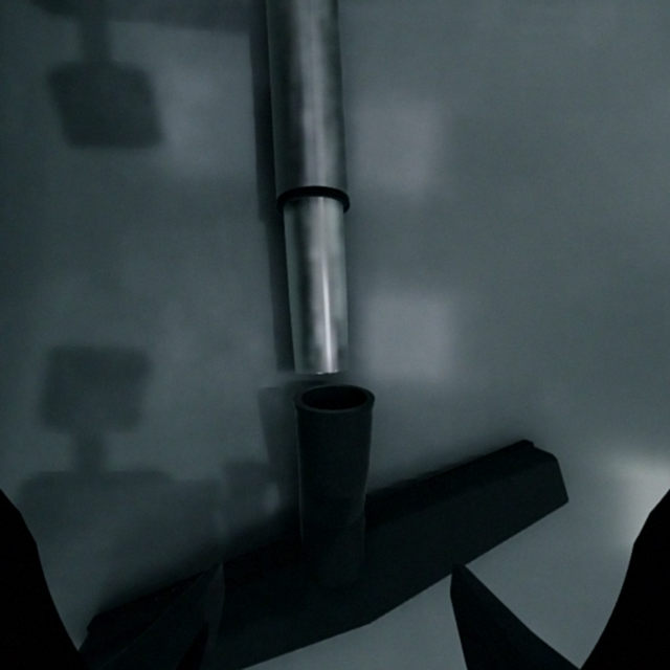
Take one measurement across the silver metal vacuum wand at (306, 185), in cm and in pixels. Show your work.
Actual size: about 3.7 cm
Endpoints: (276, 187), (347, 184)
Size in pixels = sqrt((347 - 276)^2 + (187 - 184)^2) = 71 px
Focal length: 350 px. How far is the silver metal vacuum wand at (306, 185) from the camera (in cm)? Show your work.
Depth = focal length * actual size / size in pixels = 350 * 3.7 / 71 = 18.2 cm
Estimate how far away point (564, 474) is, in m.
0.242
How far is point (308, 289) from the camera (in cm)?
17.6
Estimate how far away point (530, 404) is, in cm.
23.8
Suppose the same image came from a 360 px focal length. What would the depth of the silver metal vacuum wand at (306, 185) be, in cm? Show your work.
Depth = focal length * actual size / size in pixels = 360 * 3.7 / 71 = 18.8 cm
